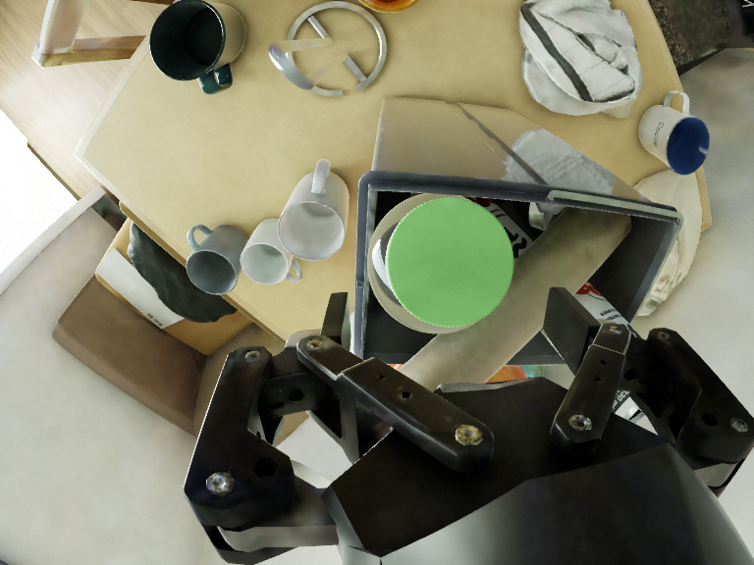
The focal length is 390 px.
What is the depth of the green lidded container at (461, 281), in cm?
17.5
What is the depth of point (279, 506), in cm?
6.8
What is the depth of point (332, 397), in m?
0.12
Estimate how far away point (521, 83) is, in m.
0.47
